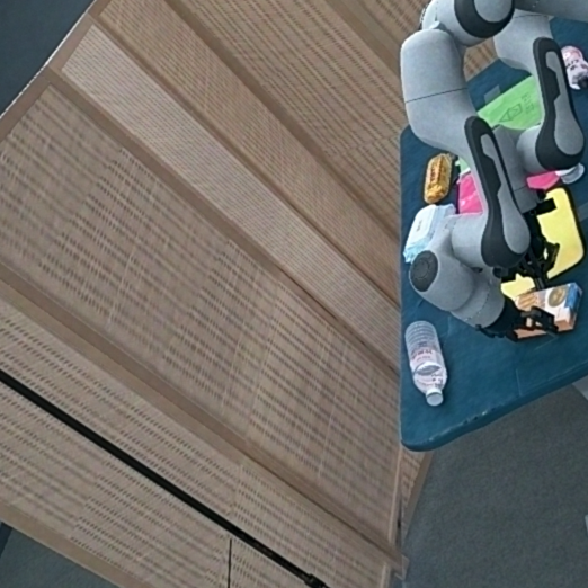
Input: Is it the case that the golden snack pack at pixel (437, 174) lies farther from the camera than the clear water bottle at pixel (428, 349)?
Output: yep
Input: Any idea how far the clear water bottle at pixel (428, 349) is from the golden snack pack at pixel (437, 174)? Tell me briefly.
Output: ~0.69 m
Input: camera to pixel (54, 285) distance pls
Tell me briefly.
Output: Looks like 1.92 m.
